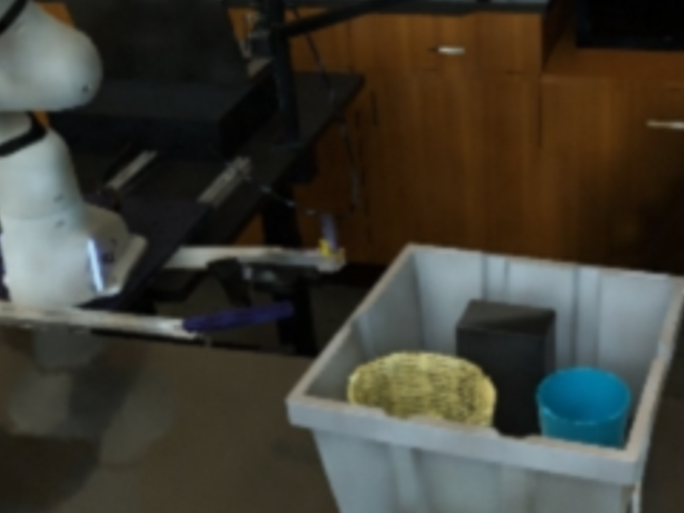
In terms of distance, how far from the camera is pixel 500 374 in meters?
1.01

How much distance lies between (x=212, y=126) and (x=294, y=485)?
3.535ft

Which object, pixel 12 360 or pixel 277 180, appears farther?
pixel 277 180

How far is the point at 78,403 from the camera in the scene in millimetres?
1218

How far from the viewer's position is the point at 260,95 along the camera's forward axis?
216.1cm

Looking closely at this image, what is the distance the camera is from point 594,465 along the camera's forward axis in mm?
788

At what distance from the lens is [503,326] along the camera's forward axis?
0.99m

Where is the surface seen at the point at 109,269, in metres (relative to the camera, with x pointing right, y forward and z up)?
(-0.335, 1.592, -0.020)

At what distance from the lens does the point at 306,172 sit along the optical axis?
6.777 ft

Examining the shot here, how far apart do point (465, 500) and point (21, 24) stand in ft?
2.76

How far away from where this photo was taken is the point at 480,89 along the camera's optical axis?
2.65m

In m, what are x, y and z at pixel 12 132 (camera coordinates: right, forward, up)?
(-0.429, 1.458, 0.163)

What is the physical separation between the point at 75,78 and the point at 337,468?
689 millimetres

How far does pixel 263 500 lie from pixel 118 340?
14.81 inches

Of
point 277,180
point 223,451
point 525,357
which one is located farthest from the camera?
point 277,180

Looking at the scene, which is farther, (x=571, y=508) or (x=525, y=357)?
(x=525, y=357)

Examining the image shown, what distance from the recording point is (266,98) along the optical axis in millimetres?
2188
